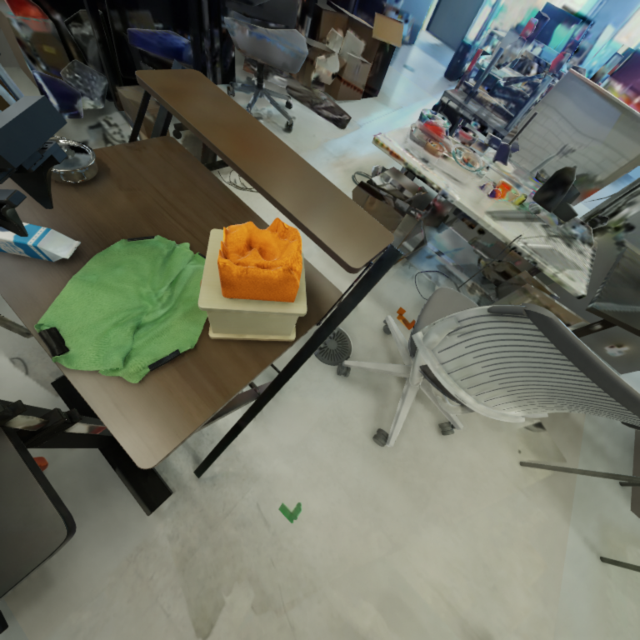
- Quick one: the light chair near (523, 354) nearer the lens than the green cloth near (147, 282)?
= No
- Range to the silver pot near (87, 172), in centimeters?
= 47.8
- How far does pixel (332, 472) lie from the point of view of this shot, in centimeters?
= 100.2
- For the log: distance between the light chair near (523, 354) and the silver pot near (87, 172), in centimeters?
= 101.4
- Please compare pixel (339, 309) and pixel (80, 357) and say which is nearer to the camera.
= pixel (80, 357)
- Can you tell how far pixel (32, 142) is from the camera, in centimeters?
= 25.2
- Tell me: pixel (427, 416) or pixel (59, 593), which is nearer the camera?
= pixel (59, 593)
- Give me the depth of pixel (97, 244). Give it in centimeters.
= 43.6
